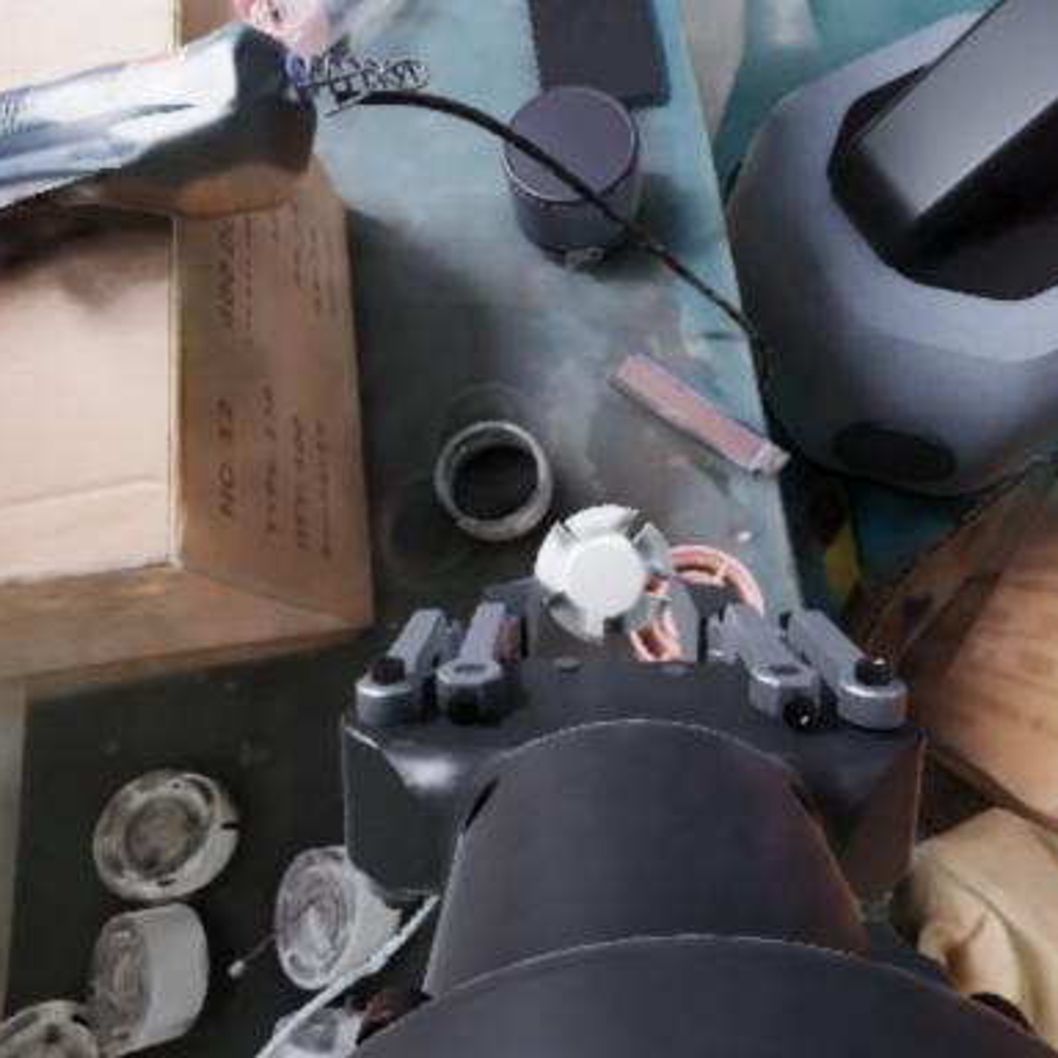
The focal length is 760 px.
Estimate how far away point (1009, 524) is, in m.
0.783
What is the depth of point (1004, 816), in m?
0.526
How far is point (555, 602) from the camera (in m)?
0.240
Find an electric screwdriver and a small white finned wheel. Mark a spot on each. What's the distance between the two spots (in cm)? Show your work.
Electric screwdriver: at (147, 144), depth ≈ 21.1 cm
Small white finned wheel: at (596, 590), depth ≈ 23.0 cm
Gap across the image ≈ 17.8 cm
Depth gap = 23.0 − 21.1 = 1.9 cm
Total distance = √(gap across the image² + depth gap²) = √(17.8² + 1.9²) = 17.9 cm
